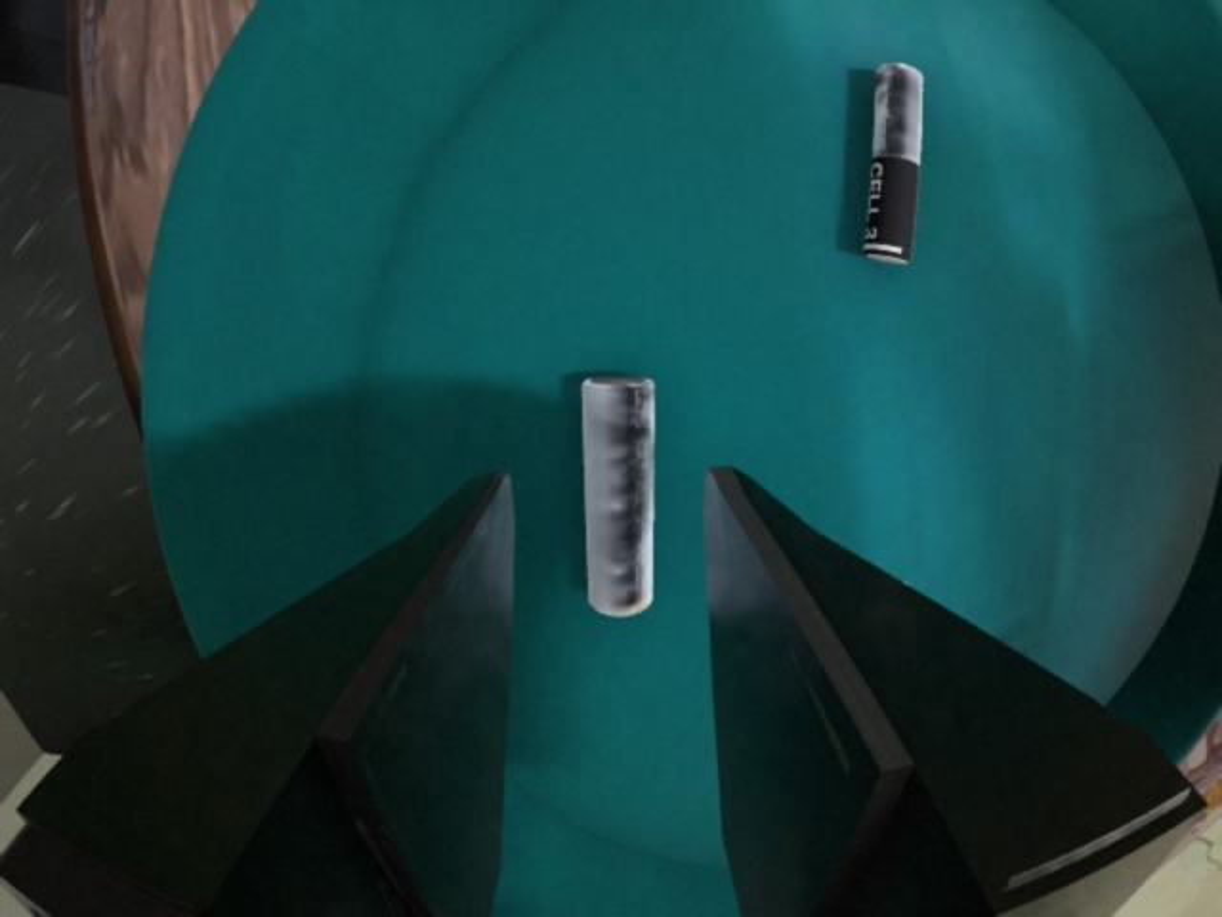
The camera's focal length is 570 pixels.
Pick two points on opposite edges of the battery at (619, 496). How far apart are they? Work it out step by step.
True span ≈ 1.4 cm
Edge pixels: (584, 496), (652, 496)
Span in pixels = 652 − 584 = 68 px
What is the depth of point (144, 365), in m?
0.076
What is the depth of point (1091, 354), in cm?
11.5
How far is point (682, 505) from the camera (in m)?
0.123
